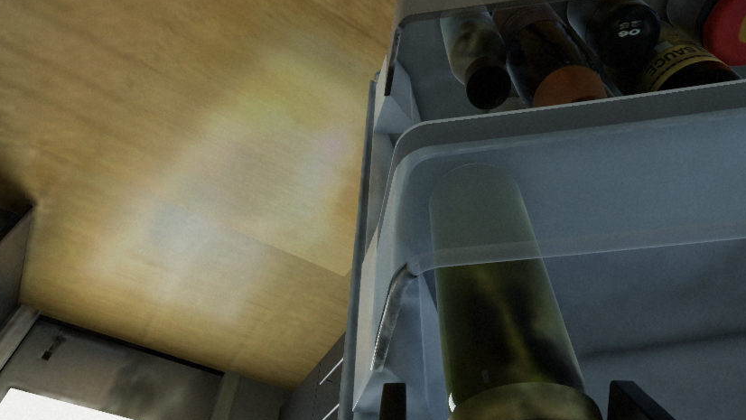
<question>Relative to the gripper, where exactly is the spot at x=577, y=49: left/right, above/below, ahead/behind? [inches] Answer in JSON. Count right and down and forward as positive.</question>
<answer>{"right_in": 3.3, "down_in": -6.3, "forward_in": 7.6}</answer>
